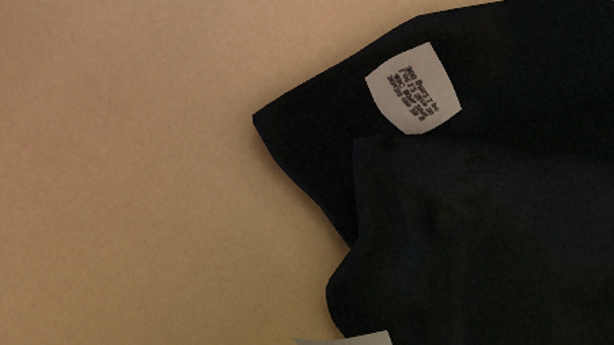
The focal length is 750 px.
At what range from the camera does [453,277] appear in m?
0.272

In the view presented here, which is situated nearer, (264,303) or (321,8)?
(264,303)

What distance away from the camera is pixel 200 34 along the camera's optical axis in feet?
1.250

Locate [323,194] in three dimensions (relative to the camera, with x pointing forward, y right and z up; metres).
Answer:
(0.343, 0.008, -0.010)

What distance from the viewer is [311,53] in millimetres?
374

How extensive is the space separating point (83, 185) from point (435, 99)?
0.171 meters

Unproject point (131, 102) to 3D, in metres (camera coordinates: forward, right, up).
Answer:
(0.372, -0.087, 0.034)

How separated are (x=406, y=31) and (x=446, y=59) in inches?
0.93

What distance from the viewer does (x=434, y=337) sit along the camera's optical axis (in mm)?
276

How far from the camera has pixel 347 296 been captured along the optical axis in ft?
1.043

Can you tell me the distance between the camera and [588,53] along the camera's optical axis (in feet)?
1.160

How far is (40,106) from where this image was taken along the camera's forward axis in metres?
0.375

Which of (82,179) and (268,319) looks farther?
(82,179)

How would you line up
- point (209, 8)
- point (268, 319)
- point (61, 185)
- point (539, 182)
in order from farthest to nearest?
1. point (209, 8)
2. point (61, 185)
3. point (268, 319)
4. point (539, 182)

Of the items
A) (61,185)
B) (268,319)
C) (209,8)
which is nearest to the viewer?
(268,319)

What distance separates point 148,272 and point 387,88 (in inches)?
5.45

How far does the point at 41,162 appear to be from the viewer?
0.366 meters

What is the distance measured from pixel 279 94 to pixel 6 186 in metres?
0.139

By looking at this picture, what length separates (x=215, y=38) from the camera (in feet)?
1.246

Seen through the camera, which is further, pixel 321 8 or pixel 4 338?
pixel 321 8

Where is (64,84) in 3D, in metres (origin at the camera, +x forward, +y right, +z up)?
(0.378, -0.121, 0.044)

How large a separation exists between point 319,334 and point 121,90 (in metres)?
0.155

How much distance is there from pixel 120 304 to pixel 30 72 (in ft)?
0.424
